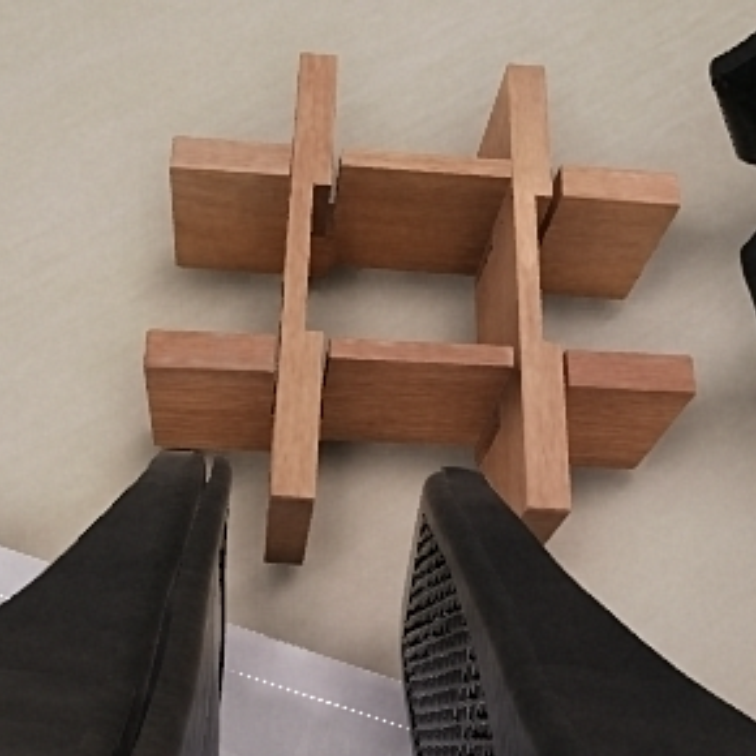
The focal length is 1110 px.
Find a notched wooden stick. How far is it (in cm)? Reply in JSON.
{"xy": [288, 434], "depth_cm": 14.4}
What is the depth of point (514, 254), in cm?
15.7
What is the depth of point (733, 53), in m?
0.16
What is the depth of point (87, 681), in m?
0.07
